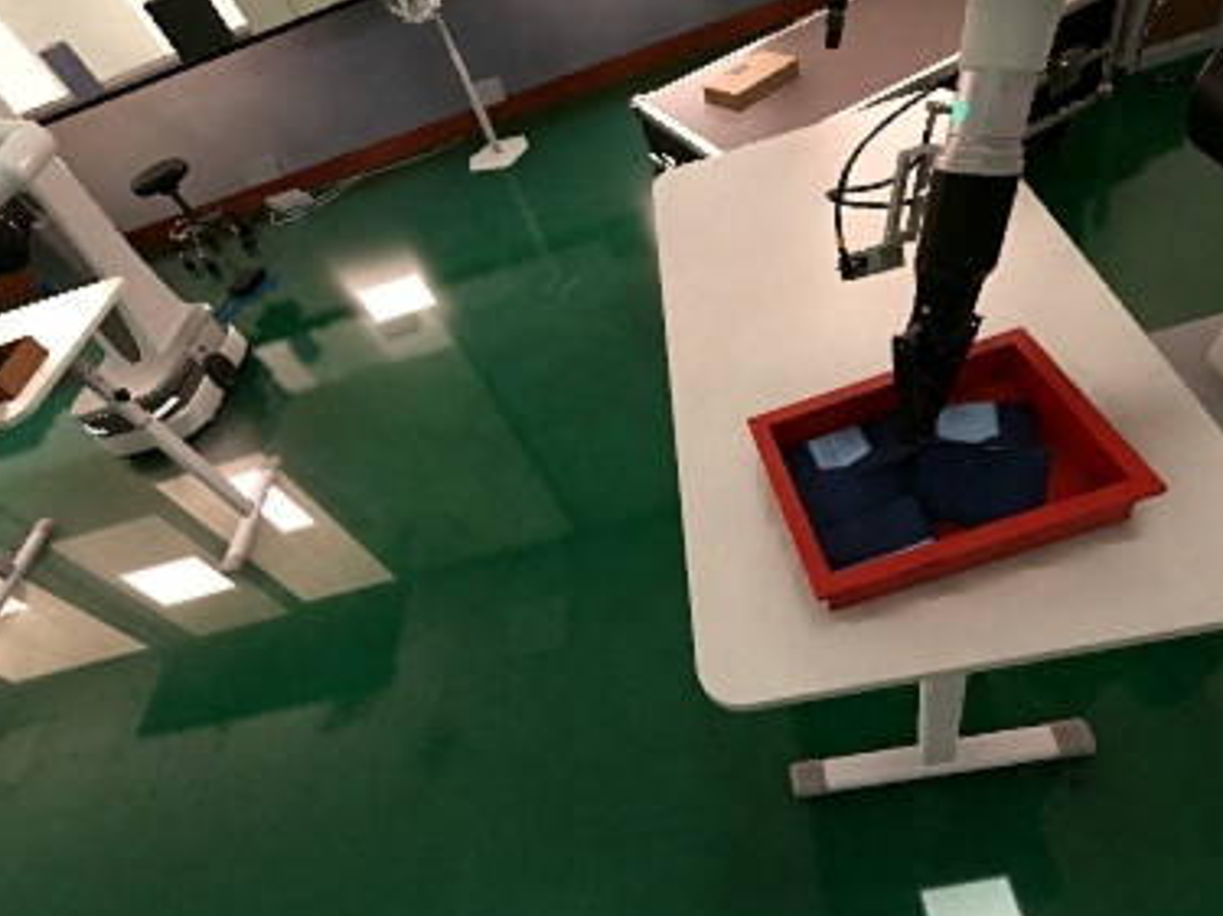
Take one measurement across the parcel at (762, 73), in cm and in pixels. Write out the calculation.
Actual size ≈ 27.8 cm
Opposite edges: (712, 104), (792, 56)
Apparent size = √((792 - 712)² + (104 - 56)²) = 93 px
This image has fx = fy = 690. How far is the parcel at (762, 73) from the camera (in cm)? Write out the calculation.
Depth = focal length × actual size / apparent size = 690 × 27.8 / 93 = 206.3 cm
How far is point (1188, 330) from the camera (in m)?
1.458
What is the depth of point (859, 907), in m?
1.218
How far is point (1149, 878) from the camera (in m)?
1.135
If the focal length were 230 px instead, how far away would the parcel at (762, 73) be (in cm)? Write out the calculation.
Depth = focal length × actual size / apparent size = 230 × 27.8 / 93 = 68.8 cm
